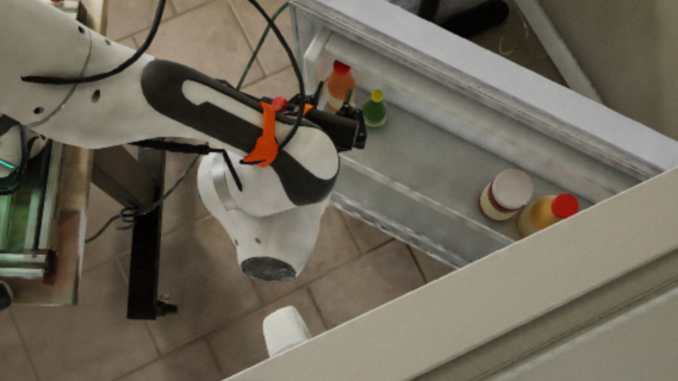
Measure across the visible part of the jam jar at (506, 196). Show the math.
Actual span ≈ 6.5 cm
Edges: (491, 181), (519, 210)
Apparent span = √((519 - 491)² + (210 - 181)²) = 40 px
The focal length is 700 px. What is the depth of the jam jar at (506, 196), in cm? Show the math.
Distance = focal length × actual span / apparent span = 700 × 6.5 / 40 = 113.8 cm
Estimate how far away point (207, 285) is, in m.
1.93
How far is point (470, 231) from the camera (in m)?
1.52
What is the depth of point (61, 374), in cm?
185.3
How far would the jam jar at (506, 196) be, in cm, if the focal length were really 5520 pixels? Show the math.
Distance = focal length × actual span / apparent span = 5520 × 6.5 / 40 = 897.0 cm
